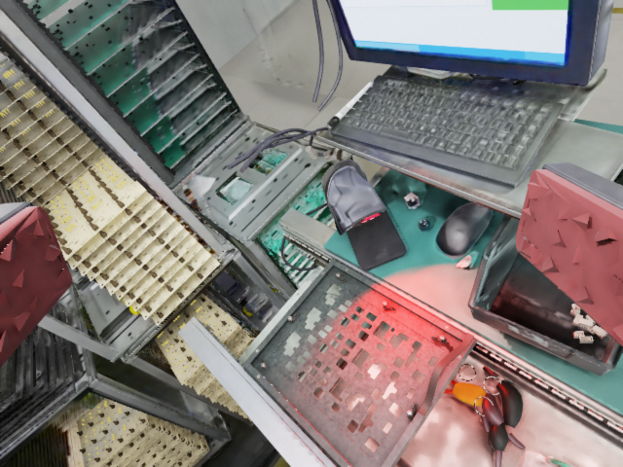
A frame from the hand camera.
What's the z-distance of the scanner at (360, 203) from the camera? (Unit: millimeters) Reply in plain English.
As far as I can tell, the scanner at (360, 203) is 521 mm from the camera.

What's the z-distance of the dark grey carrier tray at (272, 374) from the camera? (Unit: millimeters) Reply in plain English.
As far as I can tell, the dark grey carrier tray at (272, 374) is 602 mm from the camera.

What's the z-distance of the dark grey keyboard at (499, 121) from the camera? (Unit: millimeters) Reply in plain English.
As far as I can tell, the dark grey keyboard at (499, 121) is 504 mm from the camera.

What's the z-distance of the board rack at (135, 166) from the camera? (Unit: millimeters) Reply in plain English.
As far as I can tell, the board rack at (135, 166) is 644 mm from the camera.

